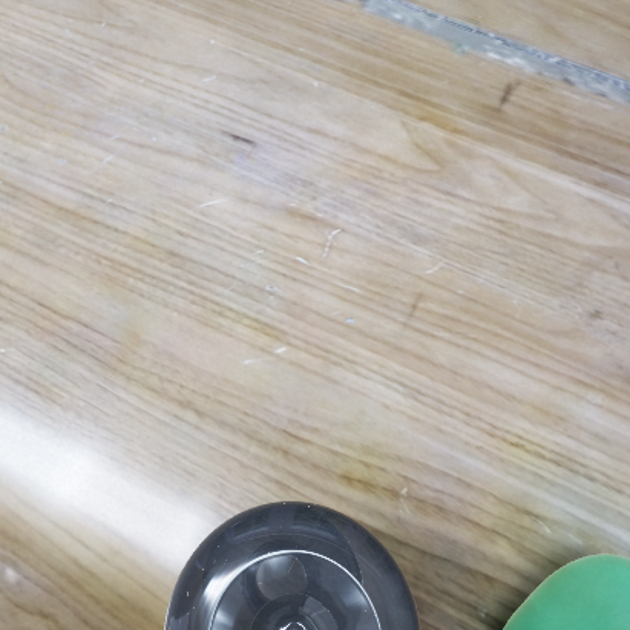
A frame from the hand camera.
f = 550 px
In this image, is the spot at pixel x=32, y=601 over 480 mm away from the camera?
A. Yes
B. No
B. No
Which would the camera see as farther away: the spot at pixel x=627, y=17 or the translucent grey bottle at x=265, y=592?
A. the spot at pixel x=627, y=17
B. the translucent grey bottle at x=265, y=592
A. the spot at pixel x=627, y=17
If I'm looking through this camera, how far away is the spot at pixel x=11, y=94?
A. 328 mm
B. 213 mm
A. 328 mm
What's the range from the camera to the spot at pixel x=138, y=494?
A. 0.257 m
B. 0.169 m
A. 0.257 m
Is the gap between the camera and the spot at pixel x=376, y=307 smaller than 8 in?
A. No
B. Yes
A. No
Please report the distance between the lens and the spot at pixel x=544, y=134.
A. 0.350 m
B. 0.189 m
A. 0.350 m
